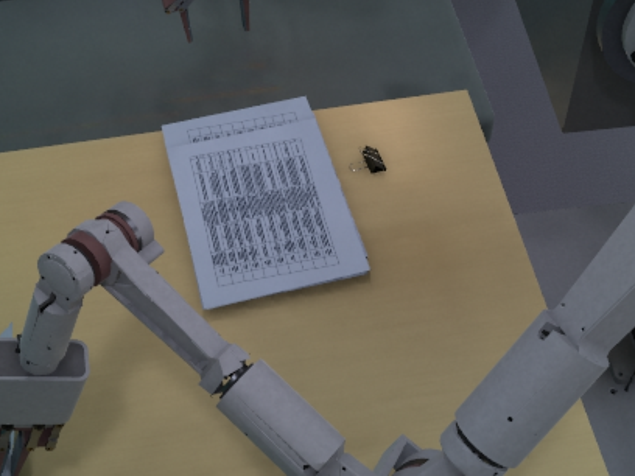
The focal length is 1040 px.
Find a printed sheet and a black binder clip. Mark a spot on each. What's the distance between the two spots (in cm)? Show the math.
Printed sheet: at (249, 209), depth ~ 140.4 cm
Black binder clip: at (371, 156), depth ~ 146.7 cm
Offset in the image plane ~ 18.1 cm
Depth offset = 146.7 - 140.4 = 6.3 cm
Straight-line distance = sqrt(offset in the image plane**2 + depth offset**2) = sqrt(18.1**2 + 6.3**2) = 19.2 cm
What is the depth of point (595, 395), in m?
1.648
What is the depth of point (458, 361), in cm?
128.2
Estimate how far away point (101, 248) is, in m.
0.837
